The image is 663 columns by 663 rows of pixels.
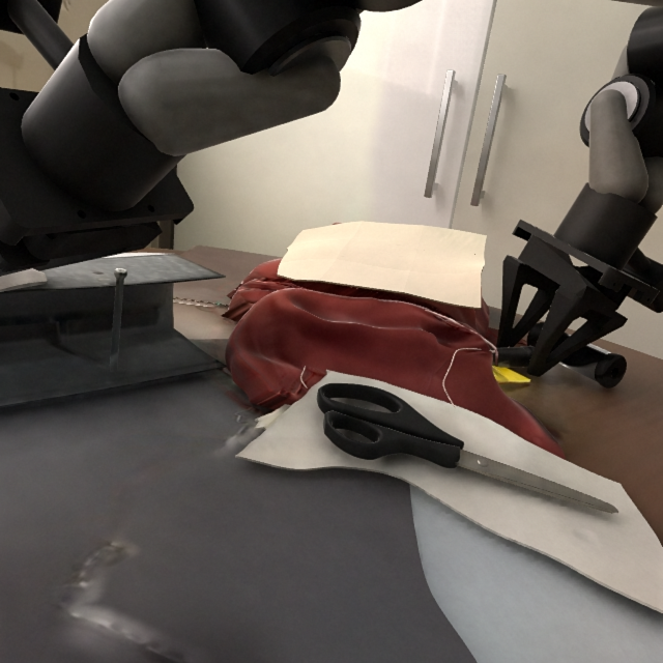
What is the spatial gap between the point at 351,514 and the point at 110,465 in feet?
0.370

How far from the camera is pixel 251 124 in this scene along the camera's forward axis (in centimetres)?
22.7

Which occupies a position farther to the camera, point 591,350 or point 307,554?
point 591,350

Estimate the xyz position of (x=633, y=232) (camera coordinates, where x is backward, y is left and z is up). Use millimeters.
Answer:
(-415, -216, 71)

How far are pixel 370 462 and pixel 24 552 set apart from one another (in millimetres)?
153

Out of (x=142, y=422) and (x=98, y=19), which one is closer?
(x=98, y=19)

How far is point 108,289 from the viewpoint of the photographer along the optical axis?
0.399m

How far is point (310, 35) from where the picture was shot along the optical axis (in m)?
0.213

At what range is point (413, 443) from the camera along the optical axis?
0.288m

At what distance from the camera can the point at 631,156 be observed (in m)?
0.406

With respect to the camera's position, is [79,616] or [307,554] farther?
[307,554]

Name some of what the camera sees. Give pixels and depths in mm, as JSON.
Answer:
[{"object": "black handled scissors", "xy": [425, 443], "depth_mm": 287}]

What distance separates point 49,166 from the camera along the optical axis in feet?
0.762

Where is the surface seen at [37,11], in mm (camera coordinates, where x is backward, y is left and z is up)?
(-247, 125, 136)

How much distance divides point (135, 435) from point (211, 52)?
0.184m

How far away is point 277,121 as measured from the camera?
0.230 meters

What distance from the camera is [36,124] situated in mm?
229

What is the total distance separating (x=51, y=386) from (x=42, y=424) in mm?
38
